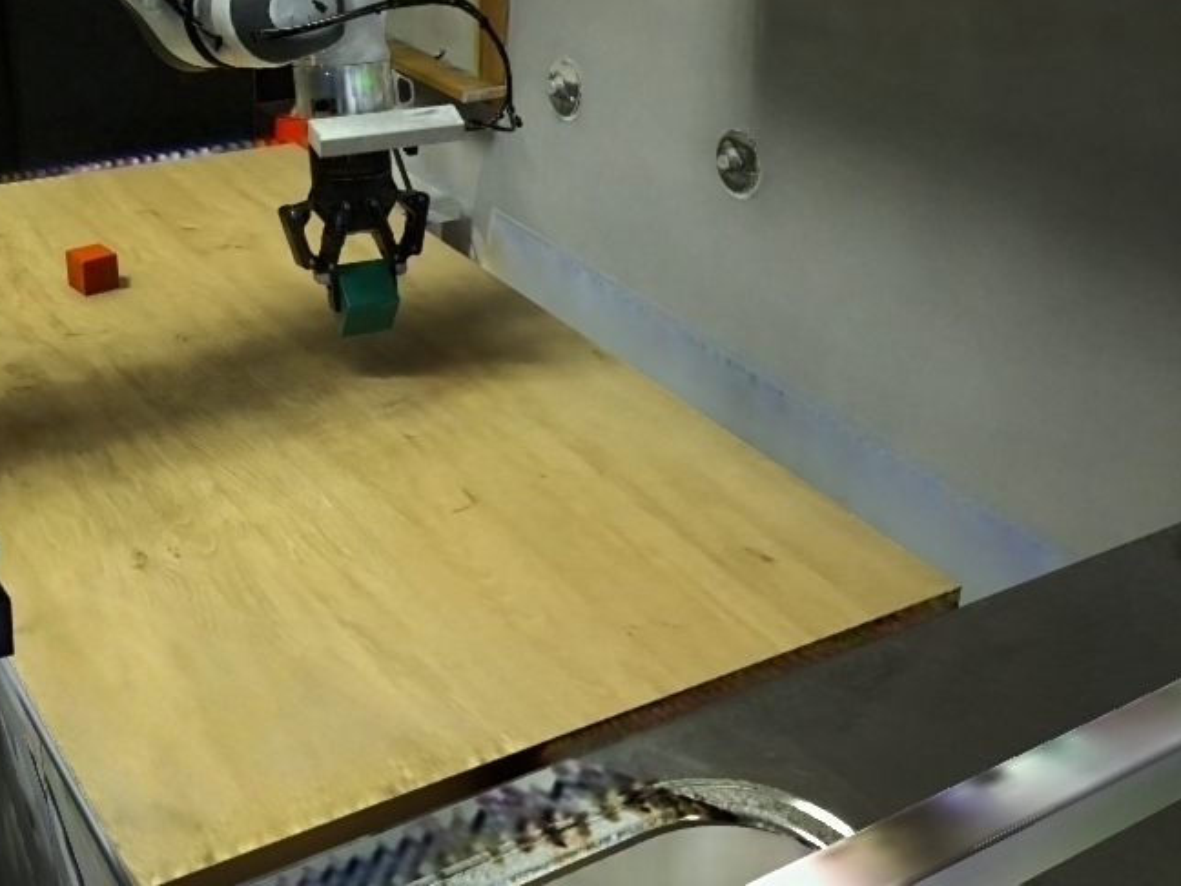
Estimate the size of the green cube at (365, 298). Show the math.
True size ~ 6.9 cm
Opposite edges: (360, 261), (370, 333)
Size in the image = sqrt((370 - 360)**2 + (333 - 261)**2) = 73 px
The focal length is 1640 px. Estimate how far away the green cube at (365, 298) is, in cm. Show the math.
Depth = focal length * true size / size in the image = 1640 * 6.9 / 73 = 155.0 cm
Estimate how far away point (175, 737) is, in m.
1.053
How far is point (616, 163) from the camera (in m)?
2.160
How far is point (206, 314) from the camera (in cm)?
166.2
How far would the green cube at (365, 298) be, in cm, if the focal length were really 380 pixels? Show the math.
Depth = focal length * true size / size in the image = 380 * 6.9 / 73 = 35.9 cm
